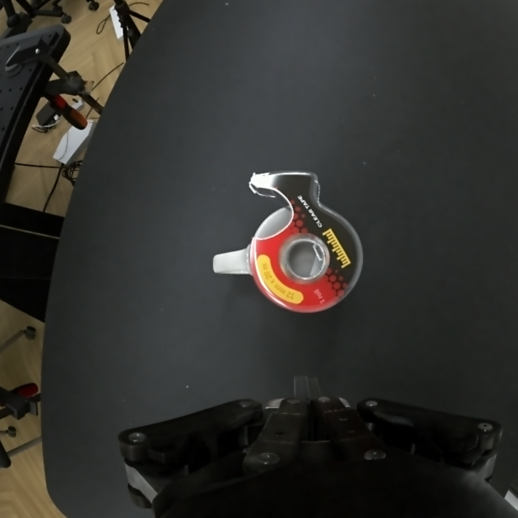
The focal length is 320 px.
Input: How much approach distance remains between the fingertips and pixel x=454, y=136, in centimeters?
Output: Roughly 15.5 cm ahead of the tips.
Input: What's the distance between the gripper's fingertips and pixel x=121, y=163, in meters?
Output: Close to 0.344 m.
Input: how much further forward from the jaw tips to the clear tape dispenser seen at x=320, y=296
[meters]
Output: Around 0.016 m to go.
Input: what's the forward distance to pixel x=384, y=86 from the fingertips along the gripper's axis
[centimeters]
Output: Approx. 15.5 cm.
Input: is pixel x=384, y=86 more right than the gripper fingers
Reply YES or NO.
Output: YES
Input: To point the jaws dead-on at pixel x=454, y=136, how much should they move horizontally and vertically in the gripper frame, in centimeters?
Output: Move the gripper 19.5 cm right and 24.0 cm up.
